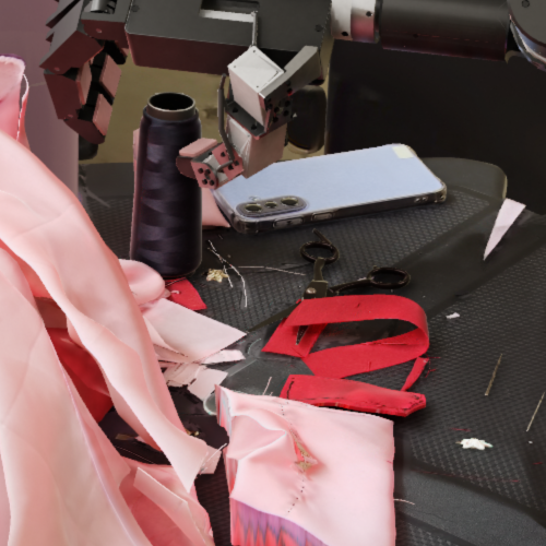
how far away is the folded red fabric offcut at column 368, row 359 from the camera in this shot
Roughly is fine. 179 centimetres.
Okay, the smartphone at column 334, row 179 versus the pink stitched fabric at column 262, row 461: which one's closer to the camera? The pink stitched fabric.
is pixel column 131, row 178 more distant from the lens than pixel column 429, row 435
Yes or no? Yes.
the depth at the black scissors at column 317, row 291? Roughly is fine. 185 centimetres.
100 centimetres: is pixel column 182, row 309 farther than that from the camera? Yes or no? Yes.
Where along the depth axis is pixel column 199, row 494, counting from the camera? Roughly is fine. 164 centimetres.
